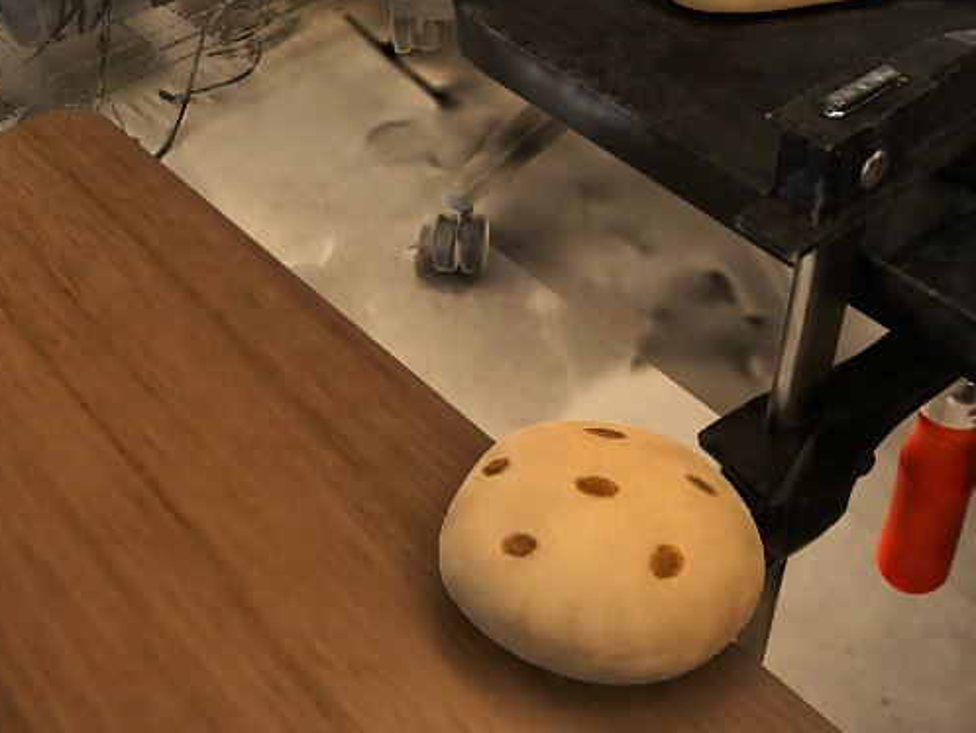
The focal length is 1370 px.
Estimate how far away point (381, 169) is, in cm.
157.1
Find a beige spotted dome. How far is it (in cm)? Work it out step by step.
Location: (647, 541)
Edge pixels: (459, 489), (751, 615)
Apparent size = sqrt((751 - 459)^2 + (615 - 489)^2) = 318 px
True size ≈ 5.3 cm
Depth = focal length * true size / apparent size = 1370 * 5.3 / 318 = 22.8 cm
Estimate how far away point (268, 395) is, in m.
0.30
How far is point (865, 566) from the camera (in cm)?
111.2
